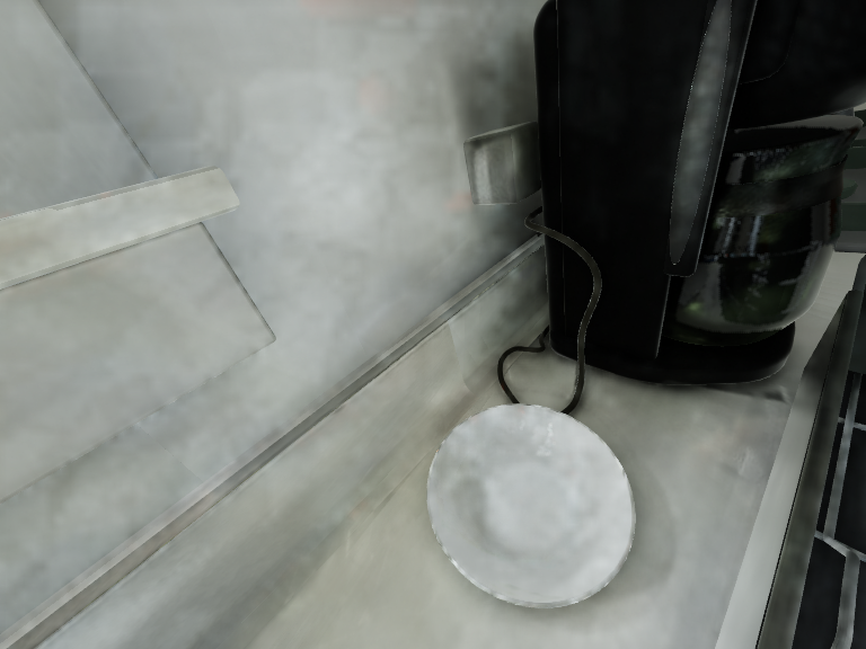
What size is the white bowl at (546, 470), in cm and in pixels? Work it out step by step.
Actual size ≈ 13.2 cm
Edge pixels: (462, 574), (599, 437)
Size in the image = √((599 - 462)² + (574 - 437)²) = 194 px
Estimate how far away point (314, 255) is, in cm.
21.1
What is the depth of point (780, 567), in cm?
9.3
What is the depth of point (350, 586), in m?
0.218
